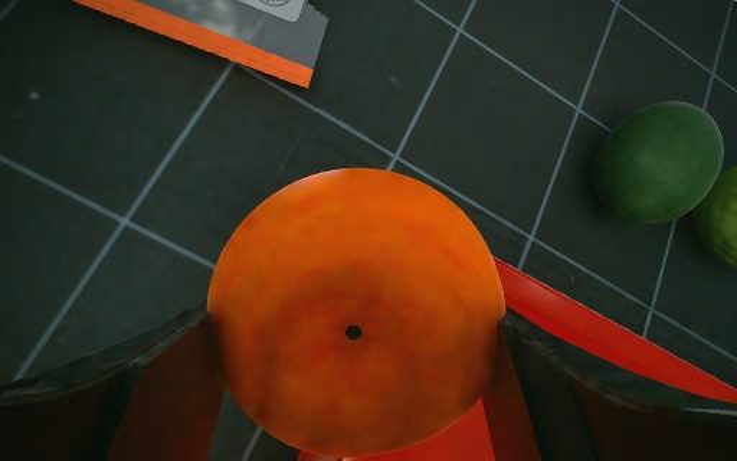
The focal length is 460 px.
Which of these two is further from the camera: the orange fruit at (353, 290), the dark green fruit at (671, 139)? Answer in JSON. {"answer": "dark green fruit"}
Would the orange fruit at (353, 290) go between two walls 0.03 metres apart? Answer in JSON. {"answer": false}
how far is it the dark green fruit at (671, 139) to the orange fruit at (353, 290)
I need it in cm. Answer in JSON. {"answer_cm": 24.9}
